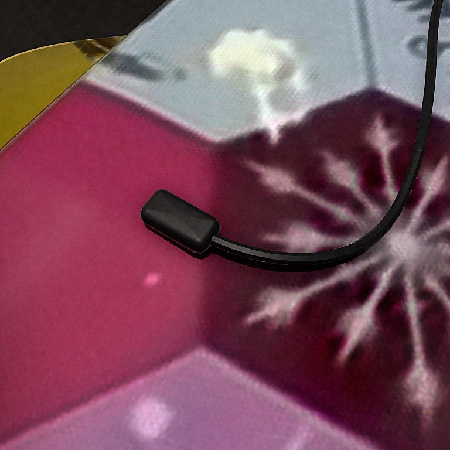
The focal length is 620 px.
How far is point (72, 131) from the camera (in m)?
0.171
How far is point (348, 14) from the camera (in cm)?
20.7
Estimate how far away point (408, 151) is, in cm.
17.7
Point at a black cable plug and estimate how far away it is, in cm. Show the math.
Location: (194, 222)
Endpoints: (147, 201), (211, 239)
Size in the image = sqrt((211 - 147)^2 + (239 - 201)^2) = 74 px
True size ≈ 1.9 cm
Distance from the camera = focal length * true size / size in the image = 620 * 1.9 / 74 = 15.9 cm
